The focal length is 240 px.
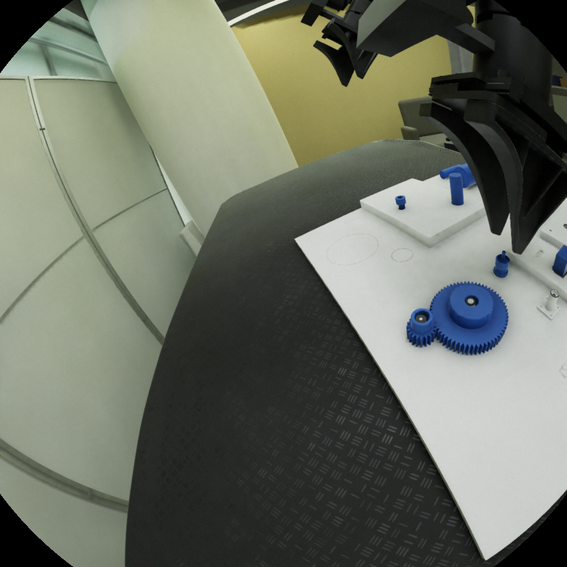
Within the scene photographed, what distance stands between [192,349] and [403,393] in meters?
0.22

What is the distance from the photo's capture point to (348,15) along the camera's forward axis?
0.25 meters

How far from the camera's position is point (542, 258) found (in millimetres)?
125

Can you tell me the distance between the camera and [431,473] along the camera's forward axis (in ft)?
0.28

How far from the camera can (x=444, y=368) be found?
126 millimetres

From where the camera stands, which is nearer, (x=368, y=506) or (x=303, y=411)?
(x=368, y=506)

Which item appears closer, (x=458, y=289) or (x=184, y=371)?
(x=458, y=289)

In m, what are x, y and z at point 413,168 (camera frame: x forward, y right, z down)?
(0.411, 0.266, -0.236)

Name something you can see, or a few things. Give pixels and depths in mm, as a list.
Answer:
- blue upright peg (457, 179): 206 mm

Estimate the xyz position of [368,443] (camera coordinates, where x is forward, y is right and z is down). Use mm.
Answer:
(118, 51, 96)

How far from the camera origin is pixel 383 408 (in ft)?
0.43

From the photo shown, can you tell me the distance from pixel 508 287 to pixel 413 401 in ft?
0.41

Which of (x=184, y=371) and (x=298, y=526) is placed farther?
(x=184, y=371)

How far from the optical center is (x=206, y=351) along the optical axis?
0.24m

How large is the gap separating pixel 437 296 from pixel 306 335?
4.48 inches

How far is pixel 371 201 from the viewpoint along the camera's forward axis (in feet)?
1.02

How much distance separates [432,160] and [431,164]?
30mm

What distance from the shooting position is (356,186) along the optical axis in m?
0.43
